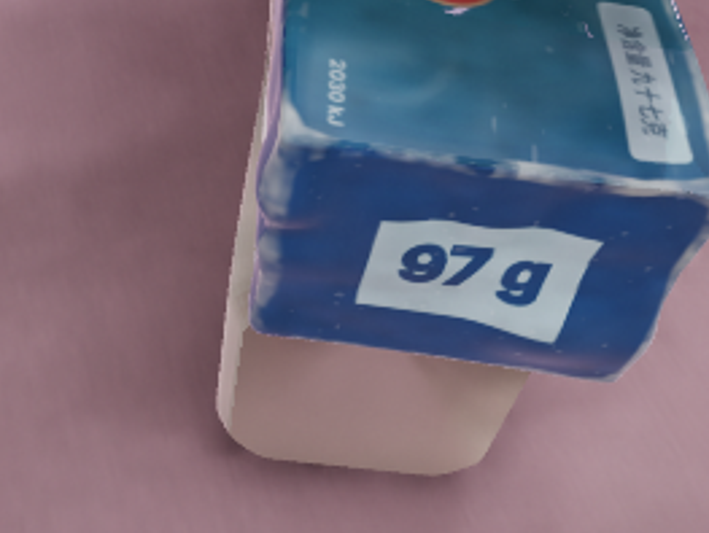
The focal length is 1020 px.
Operator: Can you measure the surface at (467, 92) to the surface at (338, 310) in centimeters?
Robot: About 4.0 cm
Operator: Find the distance between the surface at (699, 109) and the camera. (in centimeters)
Robot: About 13.1 cm
Operator: Which sits closer to the camera, the surface at (338, 310) or the surface at (645, 211), in this frame?
Robot: The surface at (645, 211)
Operator: Compare the surface at (694, 154) with the surface at (459, 402): which one is closer to the camera?
Robot: The surface at (694, 154)
Operator: Estimate depth: the surface at (467, 92). (in centimeters)
Robot: About 12.6 cm
Operator: For the log: distance between the surface at (597, 12) and the surface at (645, 211) in centimeters?
Robot: About 3.1 cm
